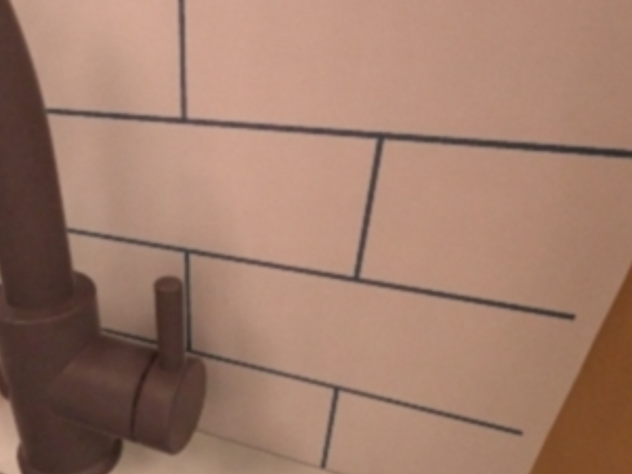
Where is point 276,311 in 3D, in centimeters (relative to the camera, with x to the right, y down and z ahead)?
(-1.3, 2.3, 14.9)

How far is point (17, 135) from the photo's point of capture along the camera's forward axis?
0.106 metres

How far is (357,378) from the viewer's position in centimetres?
15.2

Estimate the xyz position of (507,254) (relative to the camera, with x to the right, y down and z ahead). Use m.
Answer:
(0.041, 0.006, 0.131)

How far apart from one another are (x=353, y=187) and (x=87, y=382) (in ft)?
0.286

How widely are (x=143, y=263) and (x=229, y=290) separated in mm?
30

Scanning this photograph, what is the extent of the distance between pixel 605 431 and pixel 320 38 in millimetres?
102

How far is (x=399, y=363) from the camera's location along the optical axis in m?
0.148

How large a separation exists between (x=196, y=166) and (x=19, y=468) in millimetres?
115

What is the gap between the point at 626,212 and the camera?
124 millimetres

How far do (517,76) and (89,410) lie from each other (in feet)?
0.416

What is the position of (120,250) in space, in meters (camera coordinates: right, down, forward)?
(-0.063, 0.004, 0.152)

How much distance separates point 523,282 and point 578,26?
53mm

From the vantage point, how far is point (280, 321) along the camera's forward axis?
15.0cm

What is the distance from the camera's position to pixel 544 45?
0.380 ft

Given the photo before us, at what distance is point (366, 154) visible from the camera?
0.422ft

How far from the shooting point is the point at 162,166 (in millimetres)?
139

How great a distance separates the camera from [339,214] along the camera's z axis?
0.443ft
